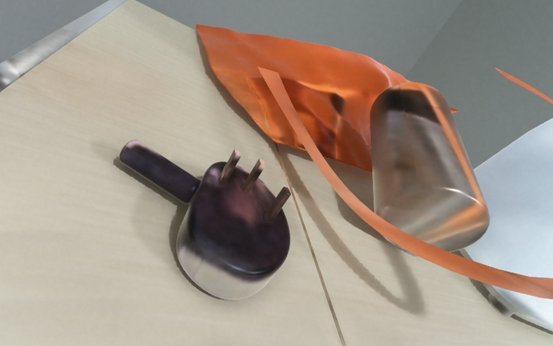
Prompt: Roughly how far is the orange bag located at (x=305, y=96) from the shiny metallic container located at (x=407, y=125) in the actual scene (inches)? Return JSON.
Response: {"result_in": 4.7}

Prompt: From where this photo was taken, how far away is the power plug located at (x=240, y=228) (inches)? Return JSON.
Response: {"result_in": 5.0}

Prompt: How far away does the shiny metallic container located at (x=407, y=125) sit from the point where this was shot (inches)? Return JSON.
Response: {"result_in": 9.1}

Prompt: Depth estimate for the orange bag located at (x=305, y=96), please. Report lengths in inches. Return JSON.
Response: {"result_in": 12.5}

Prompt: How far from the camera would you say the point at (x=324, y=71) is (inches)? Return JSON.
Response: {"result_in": 14.4}

